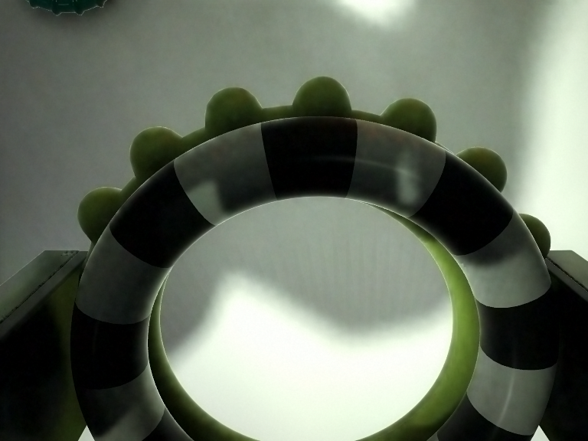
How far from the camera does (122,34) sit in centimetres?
24.8

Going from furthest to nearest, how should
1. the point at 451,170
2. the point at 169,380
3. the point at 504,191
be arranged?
the point at 504,191
the point at 169,380
the point at 451,170

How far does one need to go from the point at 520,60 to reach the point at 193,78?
146mm

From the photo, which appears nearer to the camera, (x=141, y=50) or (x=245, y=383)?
(x=141, y=50)

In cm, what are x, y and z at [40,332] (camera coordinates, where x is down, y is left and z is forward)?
(1.3, 2.8, 6.3)

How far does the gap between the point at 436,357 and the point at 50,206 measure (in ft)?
0.68

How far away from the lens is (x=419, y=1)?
24.5 cm

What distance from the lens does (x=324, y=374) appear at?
11.69 inches

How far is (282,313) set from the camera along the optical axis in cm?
28.7

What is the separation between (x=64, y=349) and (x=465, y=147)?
22.7 centimetres

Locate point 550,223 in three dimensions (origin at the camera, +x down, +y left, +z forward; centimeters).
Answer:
(0.2, -12.4, 27.4)

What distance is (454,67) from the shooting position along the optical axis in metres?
0.25

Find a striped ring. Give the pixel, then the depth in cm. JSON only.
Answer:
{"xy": [438, 177], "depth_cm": 6.0}

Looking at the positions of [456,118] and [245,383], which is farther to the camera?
[245,383]

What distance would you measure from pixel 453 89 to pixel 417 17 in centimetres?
3.6

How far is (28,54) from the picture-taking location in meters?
0.25

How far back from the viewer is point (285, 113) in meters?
0.07

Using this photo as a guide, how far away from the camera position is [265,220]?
273 millimetres
